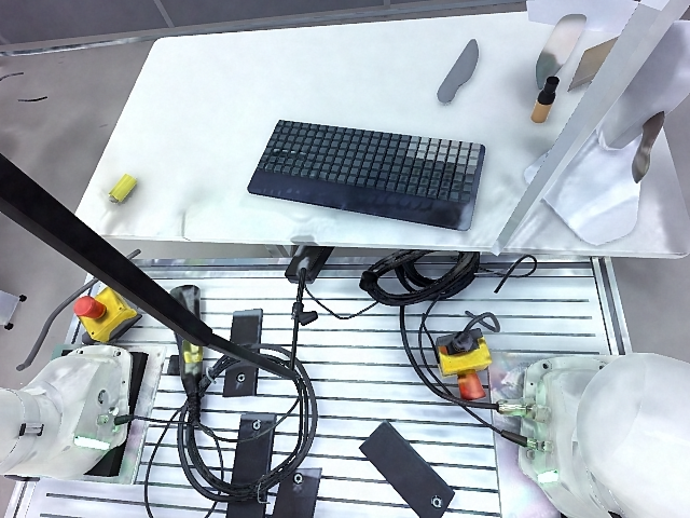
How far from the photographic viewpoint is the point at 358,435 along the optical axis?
25.20 inches

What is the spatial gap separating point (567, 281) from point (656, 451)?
0.500 metres

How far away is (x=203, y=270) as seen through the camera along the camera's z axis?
81.8 centimetres

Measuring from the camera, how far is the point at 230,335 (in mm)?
745

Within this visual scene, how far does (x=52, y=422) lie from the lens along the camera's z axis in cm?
57.7

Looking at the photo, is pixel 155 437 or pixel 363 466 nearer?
pixel 363 466

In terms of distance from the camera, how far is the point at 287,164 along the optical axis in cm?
77.3

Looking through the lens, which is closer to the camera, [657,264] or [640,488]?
[640,488]

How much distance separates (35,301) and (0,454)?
1582 mm

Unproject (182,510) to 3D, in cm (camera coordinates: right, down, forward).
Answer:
(-26.3, 40.9, 63.5)

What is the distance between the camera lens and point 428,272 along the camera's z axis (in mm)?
734

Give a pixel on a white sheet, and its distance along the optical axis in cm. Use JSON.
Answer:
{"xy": [592, 169], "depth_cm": 67.5}

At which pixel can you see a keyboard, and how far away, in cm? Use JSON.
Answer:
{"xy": [403, 183], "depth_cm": 71.6}

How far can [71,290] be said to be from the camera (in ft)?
5.786

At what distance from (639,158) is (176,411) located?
860mm

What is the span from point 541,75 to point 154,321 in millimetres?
918

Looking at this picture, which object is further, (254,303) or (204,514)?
(254,303)

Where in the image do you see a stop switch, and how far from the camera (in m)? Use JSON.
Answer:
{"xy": [102, 311], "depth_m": 0.732}

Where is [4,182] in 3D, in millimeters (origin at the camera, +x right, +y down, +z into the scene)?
(-165, -37, 190)

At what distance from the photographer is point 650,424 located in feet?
0.787
